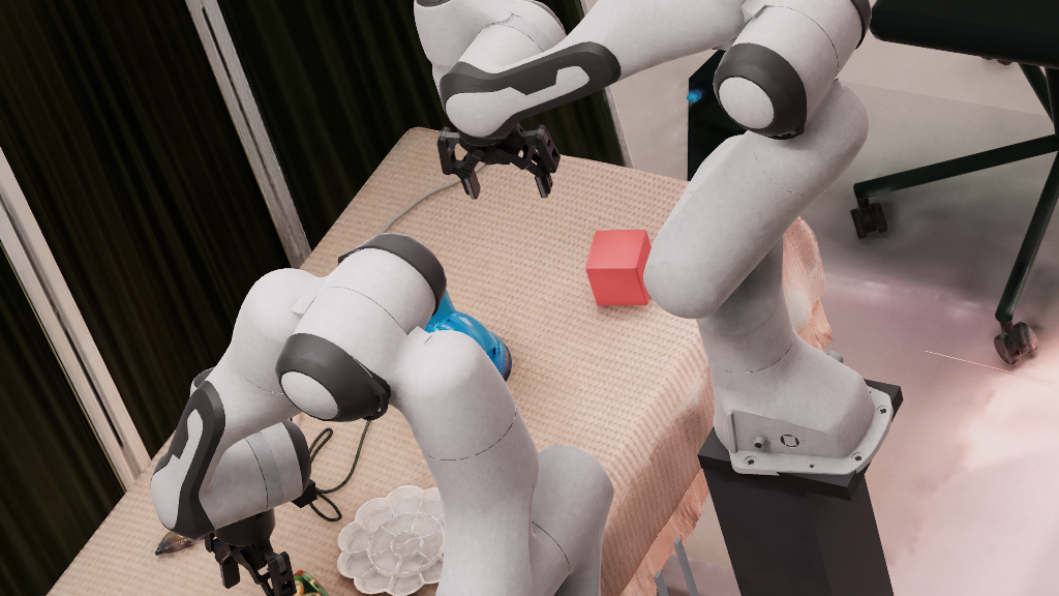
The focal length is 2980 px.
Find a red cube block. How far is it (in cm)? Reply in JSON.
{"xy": [624, 281], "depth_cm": 389.7}
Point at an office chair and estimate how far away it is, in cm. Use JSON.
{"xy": [1003, 25], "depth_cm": 451.9}
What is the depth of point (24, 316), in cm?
391.3
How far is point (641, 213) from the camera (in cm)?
405.1
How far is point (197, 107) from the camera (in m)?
4.243
